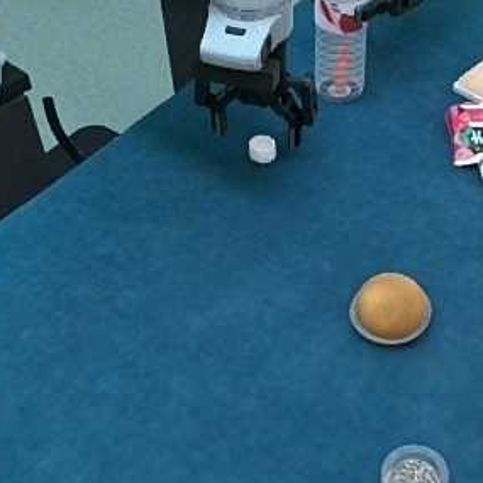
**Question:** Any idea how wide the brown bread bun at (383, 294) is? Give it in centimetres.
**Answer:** 7.4

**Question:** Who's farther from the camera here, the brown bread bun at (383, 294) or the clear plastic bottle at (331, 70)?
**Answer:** clear plastic bottle

